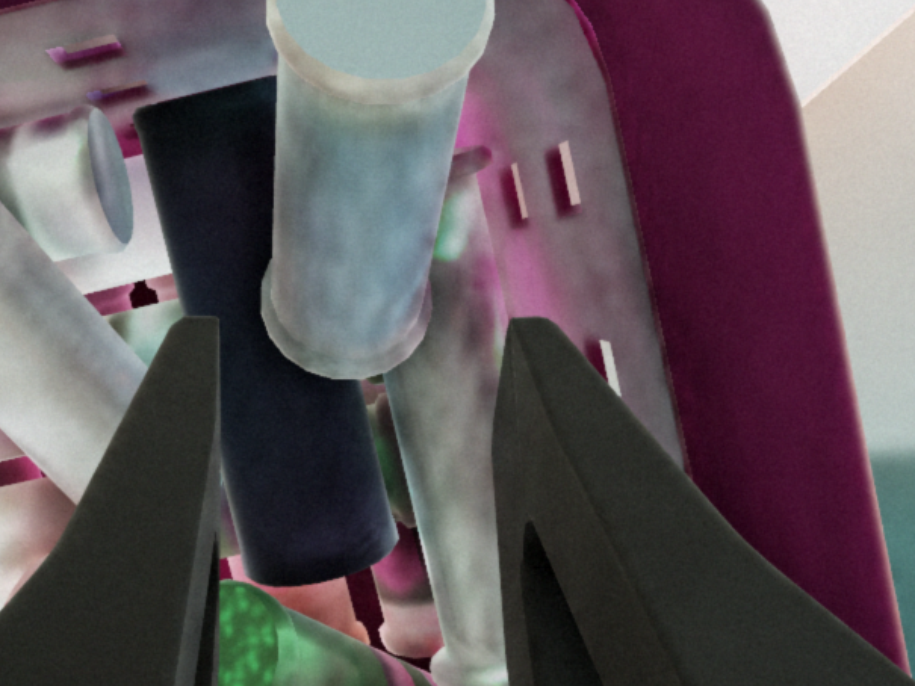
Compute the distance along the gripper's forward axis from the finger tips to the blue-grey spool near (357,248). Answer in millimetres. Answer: Approx. 17 mm.
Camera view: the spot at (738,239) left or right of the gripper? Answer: From what I can see, right.
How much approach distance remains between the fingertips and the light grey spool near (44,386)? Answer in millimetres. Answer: About 27 mm along the axis.
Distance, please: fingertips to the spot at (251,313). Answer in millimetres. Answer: It's 42 mm.
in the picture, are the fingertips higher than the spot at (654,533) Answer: Yes.
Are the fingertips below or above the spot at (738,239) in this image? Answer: The fingertips appear below the spot at (738,239) in the image.
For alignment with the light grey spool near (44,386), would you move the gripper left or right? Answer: The answer is left.
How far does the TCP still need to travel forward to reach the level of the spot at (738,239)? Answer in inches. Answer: It's 0.3 in.
